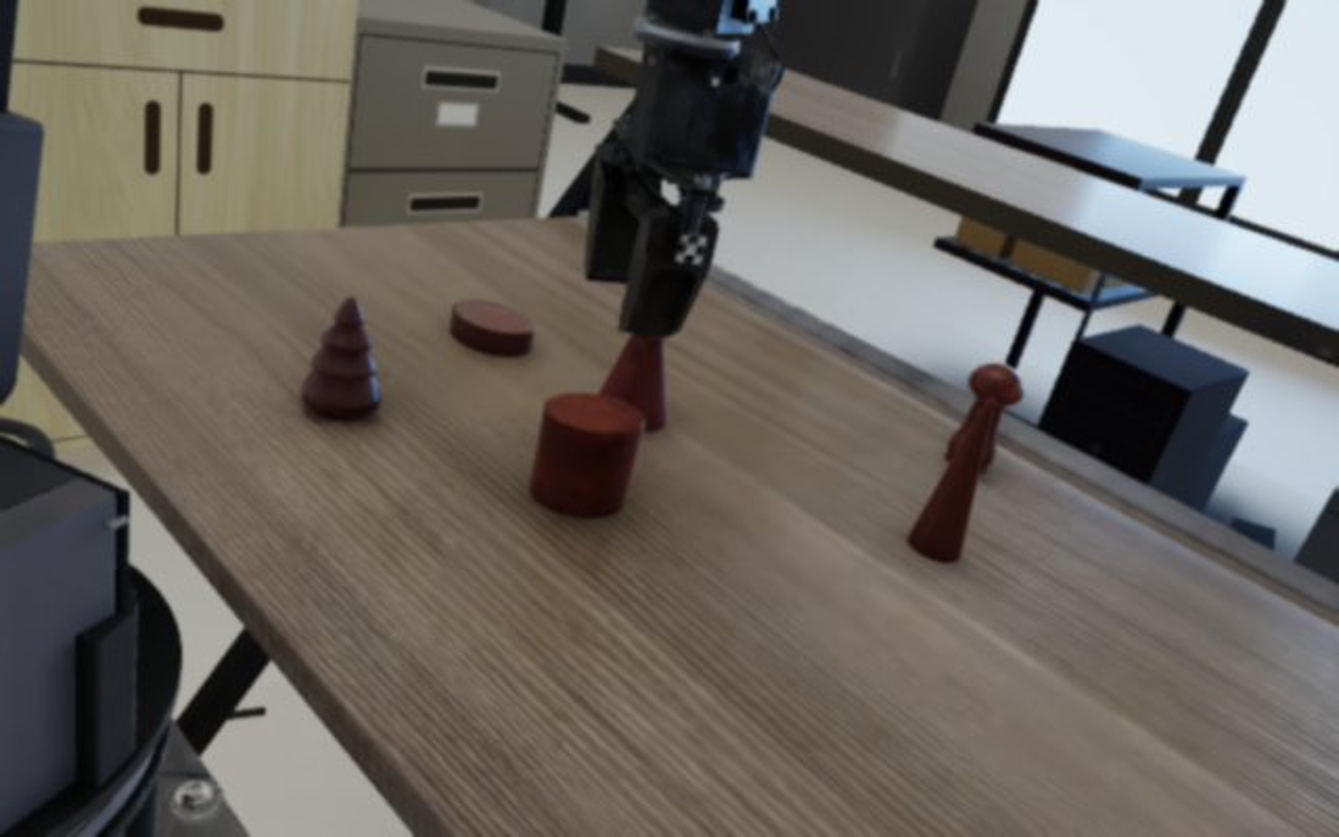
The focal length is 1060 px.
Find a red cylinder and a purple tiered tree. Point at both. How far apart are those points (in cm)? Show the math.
Red cylinder: pixel (609, 434), depth ≈ 41.7 cm
Purple tiered tree: pixel (342, 394), depth ≈ 45.3 cm
Gap across the image ≈ 11.7 cm
Depth gap = 45.3 - 41.7 = 3.6 cm
Straight-line distance = sqrt(gap across the image^2 + depth gap^2) = sqrt(11.7^2 + 3.6^2) = 12.2 cm
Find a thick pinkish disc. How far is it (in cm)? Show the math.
Pixel: (515, 333)
Edges: (450, 320), (533, 336)
Span in pixels = sqrt((533 - 450)^2 + (336 - 320)^2) = 85 px
Real span ≈ 4.5 cm
Distance = focal length * real span / span in pixels = 1060 * 4.5 / 85 = 56.1 cm
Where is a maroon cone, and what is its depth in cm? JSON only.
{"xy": [946, 503], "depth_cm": 45.9}
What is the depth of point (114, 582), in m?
0.15
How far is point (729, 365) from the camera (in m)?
0.62
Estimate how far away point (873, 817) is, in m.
0.32
